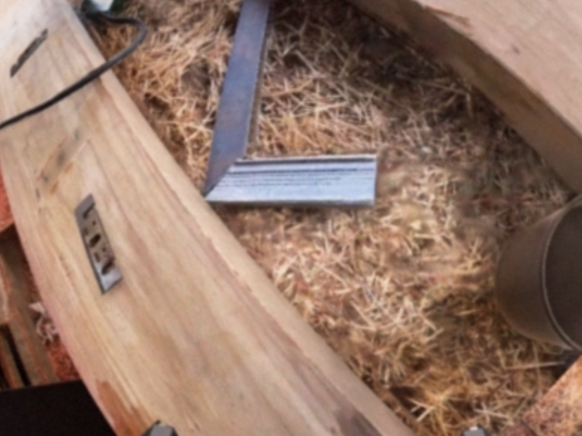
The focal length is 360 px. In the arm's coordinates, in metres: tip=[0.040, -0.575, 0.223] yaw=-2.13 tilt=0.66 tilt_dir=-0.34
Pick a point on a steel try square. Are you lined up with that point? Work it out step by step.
Steel try square: pixel (296, 172)
Going straight down, the gripper lands at: (360, 352)
Error right in the image ≈ -0.049 m
Error up in the image ≈ 0.141 m
Image right, in the arm's axes = (cos(yaw), sin(yaw)) = (cos(-2.13), sin(-2.13)) = (-0.531, -0.848)
Image up, in the arm's axes = (-sin(yaw), cos(yaw)) = (0.848, -0.531)
Move = error right · image right + error up · image up = -0.049 · (-0.531, -0.848) + 0.141 · (0.848, -0.531) = (0.146, -0.033) m
New position = tip + move = (0.040, -0.575) + (0.146, -0.033) = (0.186, -0.608) m
Length of the move = √(0.146² + (-0.033)²) = 0.150 m
Lined up (within 0.02 m)? 0.150 ≥ 0.02, so no
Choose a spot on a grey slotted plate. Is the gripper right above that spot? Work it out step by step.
Grey slotted plate: pixel (100, 251)
Going straight down, the gripper lands at: (360, 352)
Error right in the image ≈ -0.193 m
Error up in the image ≈ 0.069 m
Image right, in the arm's axes = (cos(yaw), sin(yaw)) = (cos(-2.13), sin(-2.13)) = (-0.531, -0.848)
Image up, in the arm's axes = (-sin(yaw), cos(yaw)) = (0.848, -0.531)
Move = error right · image right + error up · image up = -0.193 · (-0.531, -0.848) + 0.069 · (0.848, -0.531) = (0.161, 0.127) m
New position = tip + move = (0.040, -0.575) + (0.161, 0.127) = (0.201, -0.448) m
Length of the move = √(0.161² + 0.127²) = 0.205 m
Lined up (within 0.02 m)? 0.205 ≥ 0.02, so no
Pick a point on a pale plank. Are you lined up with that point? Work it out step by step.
Pale plank: pixel (572, 82)
Going straight down, the gripper lands at: (360, 352)
Error right in the image ≈ 0.161 m
Error up in the image ≈ 0.181 m
Image right, in the arm's axes = (cos(yaw), sin(yaw)) = (cos(-2.13), sin(-2.13)) = (-0.531, -0.848)
Image up, in the arm's axes = (-sin(yaw), cos(yaw)) = (0.848, -0.531)
Move = error right · image right + error up · image up = 0.161 · (-0.531, -0.848) + 0.181 · (0.848, -0.531) = (0.068, -0.233) m
New position = tip + move = (0.040, -0.575) + (0.068, -0.233) = (0.108, -0.808) m
Length of the move = √(0.068² + (-0.233)²) = 0.243 m
Lined up (within 0.02 m)? 0.243 ≥ 0.02, so no
